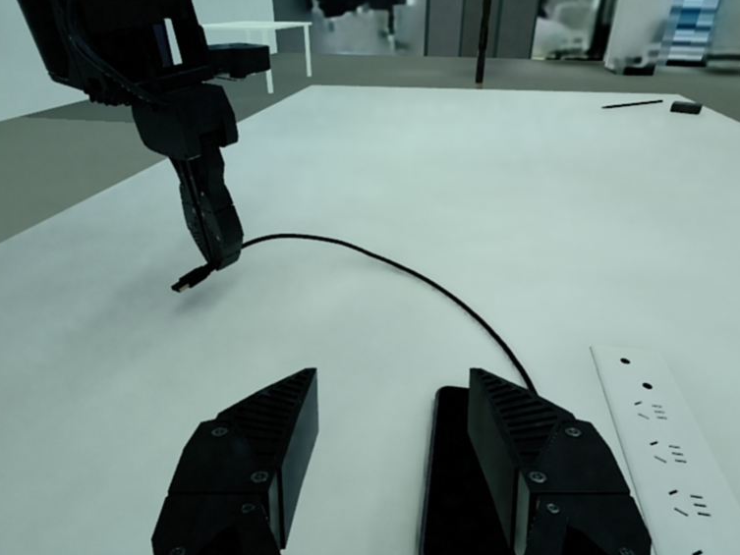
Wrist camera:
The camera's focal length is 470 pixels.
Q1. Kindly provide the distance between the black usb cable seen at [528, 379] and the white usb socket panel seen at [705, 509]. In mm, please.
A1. Looks like 147 mm.

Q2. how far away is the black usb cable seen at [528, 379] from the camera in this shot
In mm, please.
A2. It's roughly 408 mm from the lens.

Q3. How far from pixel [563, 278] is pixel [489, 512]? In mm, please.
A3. I get 351 mm.

